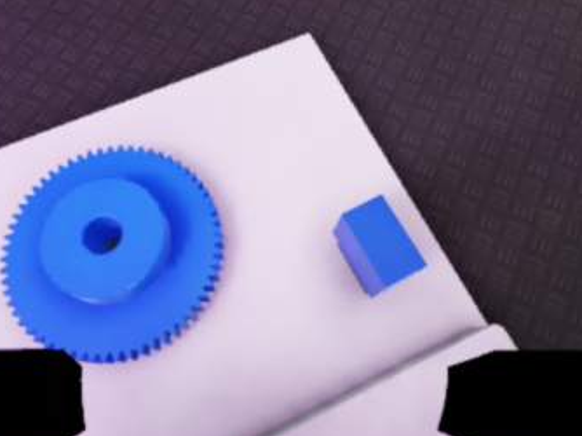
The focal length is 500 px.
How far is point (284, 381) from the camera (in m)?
0.14
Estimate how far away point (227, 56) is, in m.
0.19
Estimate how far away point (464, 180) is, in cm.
16.9
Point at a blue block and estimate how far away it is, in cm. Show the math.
Location: (372, 253)
Edges: (353, 207), (399, 284)
Span in the image = √((399 - 353)² + (284 - 207)²) = 90 px
Actual span ≈ 2.2 cm
Distance from the camera = focal length × actual span / span in the image = 500 × 2.2 / 90 = 12.2 cm
